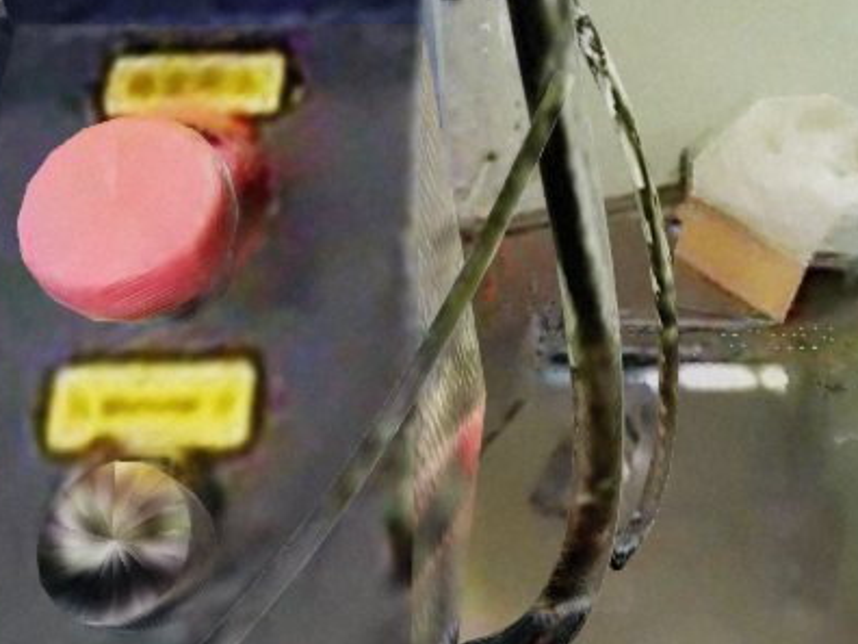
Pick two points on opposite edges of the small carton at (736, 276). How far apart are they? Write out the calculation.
Physical size ≈ 17.9 cm
Endpoints: (676, 248), (792, 302)
Size in pixels = √((792 - 676)² + (302 - 248)²) = 128 px
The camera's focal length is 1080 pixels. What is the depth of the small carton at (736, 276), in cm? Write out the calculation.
Depth = focal length × physical size / size in pixels = 1080 × 17.9 / 128 = 151.0 cm
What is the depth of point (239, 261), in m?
0.229
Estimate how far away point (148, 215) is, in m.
0.198
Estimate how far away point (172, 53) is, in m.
0.253
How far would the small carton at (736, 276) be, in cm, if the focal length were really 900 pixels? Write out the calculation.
Depth = focal length × physical size / size in pixels = 900 × 17.9 / 128 = 125.9 cm
